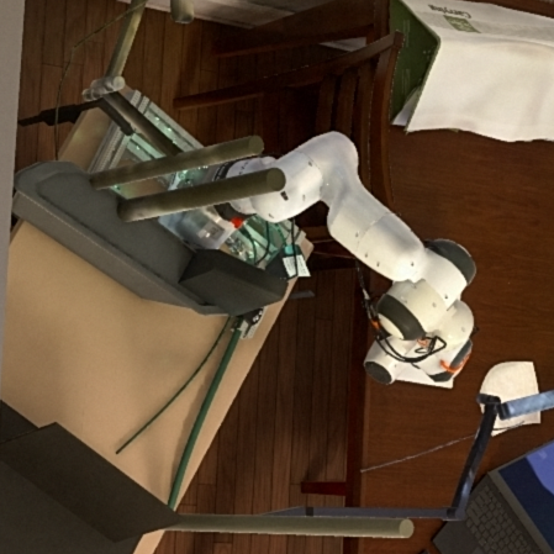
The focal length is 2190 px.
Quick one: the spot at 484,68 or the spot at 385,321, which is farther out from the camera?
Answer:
spot at 484,68
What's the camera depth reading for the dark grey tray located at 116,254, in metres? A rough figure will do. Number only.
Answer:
4.3
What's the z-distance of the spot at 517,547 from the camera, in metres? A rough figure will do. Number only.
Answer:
5.1
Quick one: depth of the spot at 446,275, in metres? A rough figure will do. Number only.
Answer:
4.2
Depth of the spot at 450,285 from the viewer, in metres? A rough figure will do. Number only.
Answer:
4.2
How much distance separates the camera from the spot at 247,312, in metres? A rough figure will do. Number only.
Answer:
4.6
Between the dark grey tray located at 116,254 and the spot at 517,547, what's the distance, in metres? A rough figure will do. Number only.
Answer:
1.4
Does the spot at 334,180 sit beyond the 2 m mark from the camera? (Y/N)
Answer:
Y
